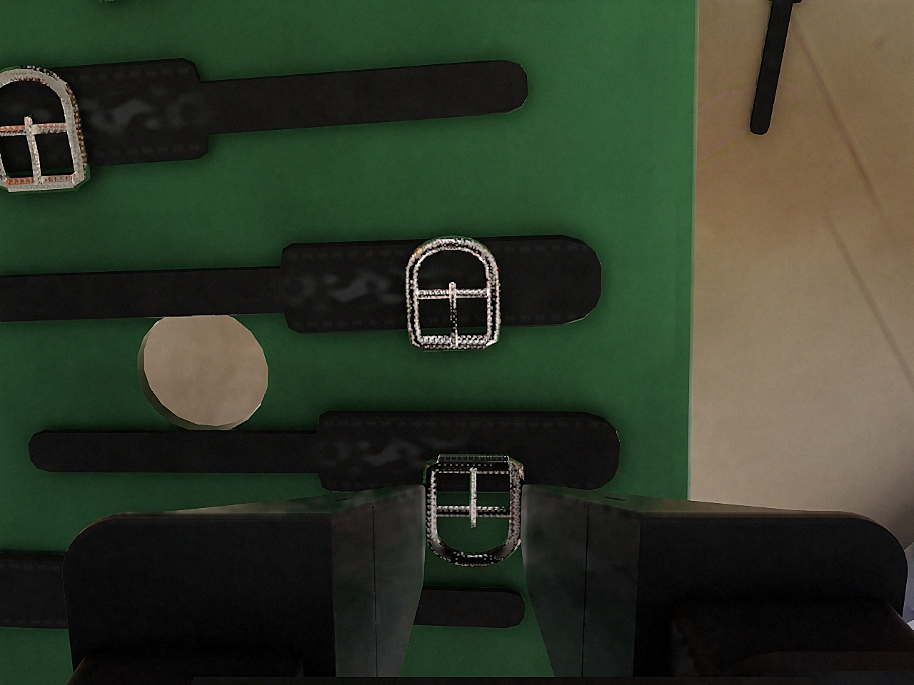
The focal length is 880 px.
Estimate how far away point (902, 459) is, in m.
0.493
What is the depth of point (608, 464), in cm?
18.9
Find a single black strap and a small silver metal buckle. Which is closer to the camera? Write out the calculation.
Single black strap: pixel (766, 106), depth ≈ 43.6 cm
Small silver metal buckle: pixel (410, 274), depth ≈ 17.4 cm
Comparison: 17.4 < 43.6
Closer: small silver metal buckle
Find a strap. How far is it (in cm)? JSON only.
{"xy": [338, 296], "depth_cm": 17.9}
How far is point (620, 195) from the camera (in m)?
0.176
